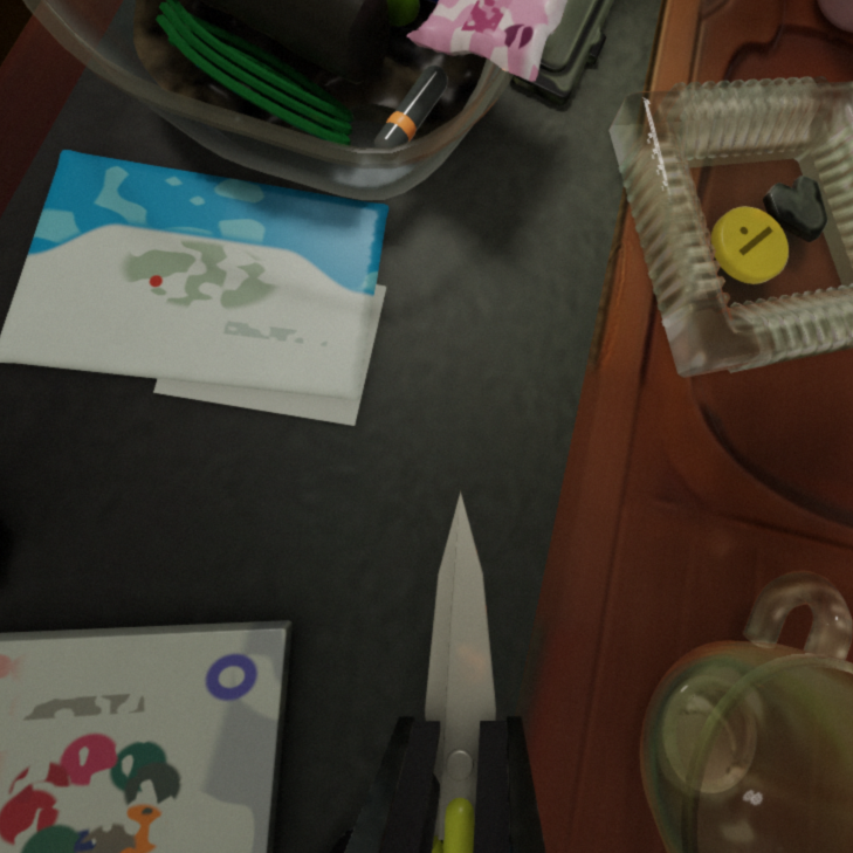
line length the clear glass ashtray seen at (x=665, y=138) to the white blue flat rectangle seen at (x=117, y=274): 29.3cm.
the glass cup seen at (x=809, y=804) distance from viewpoint: 23.3cm.
object width the white blue flat rectangle seen at (x=117, y=274): 10.9cm.
